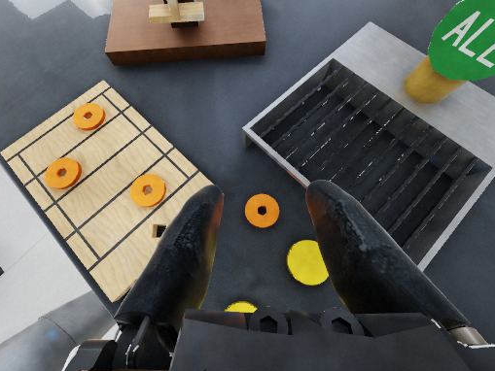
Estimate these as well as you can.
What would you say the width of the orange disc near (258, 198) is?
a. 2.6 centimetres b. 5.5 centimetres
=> a
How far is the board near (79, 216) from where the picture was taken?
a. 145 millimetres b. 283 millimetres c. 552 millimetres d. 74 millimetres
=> a
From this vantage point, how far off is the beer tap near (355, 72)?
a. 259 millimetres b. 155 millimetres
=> b
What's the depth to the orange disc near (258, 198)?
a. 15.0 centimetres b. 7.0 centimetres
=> a
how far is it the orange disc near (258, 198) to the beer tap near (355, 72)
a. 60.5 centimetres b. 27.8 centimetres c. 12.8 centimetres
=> c
